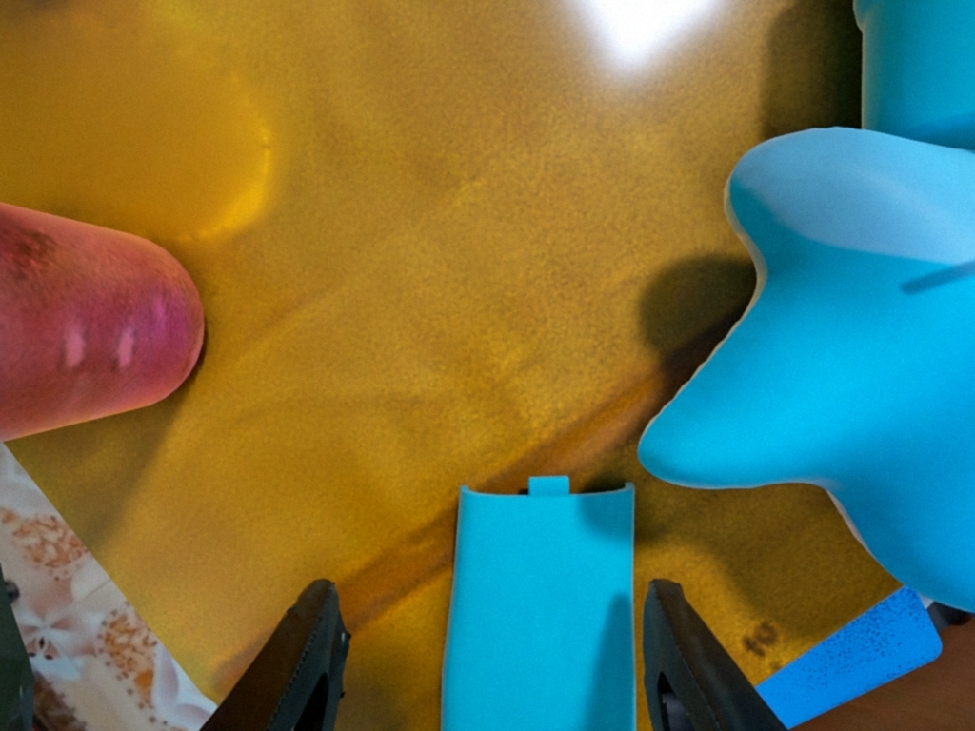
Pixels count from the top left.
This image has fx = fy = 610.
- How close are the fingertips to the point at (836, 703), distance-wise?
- ~218 mm
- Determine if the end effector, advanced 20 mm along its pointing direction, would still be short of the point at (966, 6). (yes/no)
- yes
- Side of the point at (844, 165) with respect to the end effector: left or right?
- right
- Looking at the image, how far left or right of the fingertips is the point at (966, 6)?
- right by 65 mm
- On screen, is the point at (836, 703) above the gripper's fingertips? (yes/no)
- no
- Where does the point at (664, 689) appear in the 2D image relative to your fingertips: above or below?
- below
